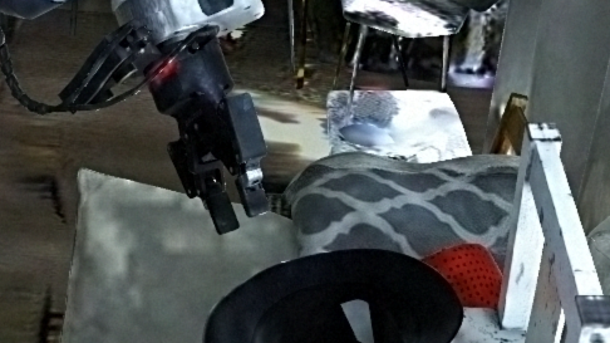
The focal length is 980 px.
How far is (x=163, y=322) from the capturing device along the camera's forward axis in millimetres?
1242

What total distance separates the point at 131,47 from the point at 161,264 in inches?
19.67

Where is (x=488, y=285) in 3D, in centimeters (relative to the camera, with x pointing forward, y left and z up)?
(113.0, -21.5, -13.4)

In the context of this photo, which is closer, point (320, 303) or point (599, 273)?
point (320, 303)

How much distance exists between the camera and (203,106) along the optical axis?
89.0cm

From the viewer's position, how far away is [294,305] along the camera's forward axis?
0.943m

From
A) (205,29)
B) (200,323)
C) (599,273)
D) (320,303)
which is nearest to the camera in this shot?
(205,29)

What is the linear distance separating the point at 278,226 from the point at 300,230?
0.048 metres

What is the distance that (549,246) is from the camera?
0.812 m

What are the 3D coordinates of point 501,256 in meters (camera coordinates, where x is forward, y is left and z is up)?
(1.246, -0.254, -0.111)

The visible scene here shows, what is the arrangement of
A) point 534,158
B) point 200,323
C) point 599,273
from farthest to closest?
point 200,323 → point 599,273 → point 534,158

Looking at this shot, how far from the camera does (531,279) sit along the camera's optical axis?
0.971 metres

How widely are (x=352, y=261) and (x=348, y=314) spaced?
0.183 feet

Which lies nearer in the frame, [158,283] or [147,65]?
[147,65]

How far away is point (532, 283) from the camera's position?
974 mm

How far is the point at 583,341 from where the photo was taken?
27.28 inches

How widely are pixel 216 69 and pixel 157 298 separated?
1.450 ft

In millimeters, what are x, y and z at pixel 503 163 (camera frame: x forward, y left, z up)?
(1362, -281, 10)

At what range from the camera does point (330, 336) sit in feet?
3.227

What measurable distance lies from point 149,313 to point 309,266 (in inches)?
13.57

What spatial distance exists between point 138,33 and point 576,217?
38.5cm

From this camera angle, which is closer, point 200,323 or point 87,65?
point 87,65

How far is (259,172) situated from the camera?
0.872 m
